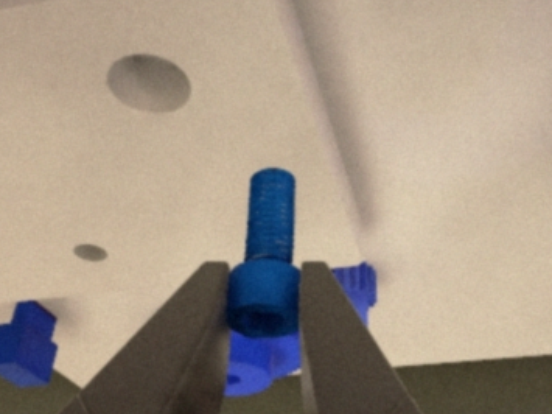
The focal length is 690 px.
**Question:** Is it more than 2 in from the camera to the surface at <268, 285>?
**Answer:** Yes

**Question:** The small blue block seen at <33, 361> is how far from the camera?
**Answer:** 9.8 in

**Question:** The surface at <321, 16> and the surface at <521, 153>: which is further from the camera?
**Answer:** The surface at <521, 153>

